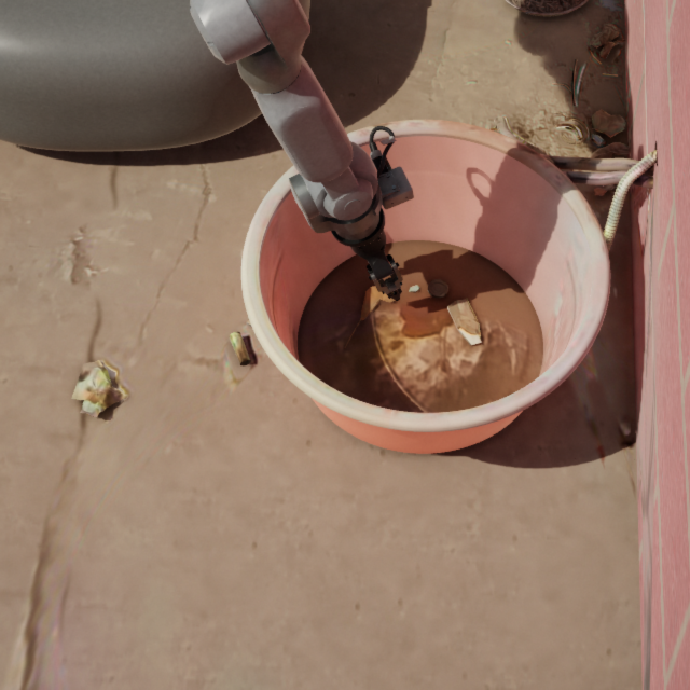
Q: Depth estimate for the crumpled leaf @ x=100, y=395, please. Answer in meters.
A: 3.29 metres.
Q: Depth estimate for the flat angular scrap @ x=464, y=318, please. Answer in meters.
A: 3.35 metres.
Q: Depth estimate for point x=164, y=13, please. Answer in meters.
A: 3.31 metres.
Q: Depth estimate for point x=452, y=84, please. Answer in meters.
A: 3.58 metres.
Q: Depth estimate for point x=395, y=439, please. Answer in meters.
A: 3.19 metres.
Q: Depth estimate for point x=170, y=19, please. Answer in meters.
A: 3.31 metres.
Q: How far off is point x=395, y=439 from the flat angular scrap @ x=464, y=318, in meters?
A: 0.24 metres.
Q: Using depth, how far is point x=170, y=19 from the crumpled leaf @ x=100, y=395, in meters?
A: 0.51 metres.
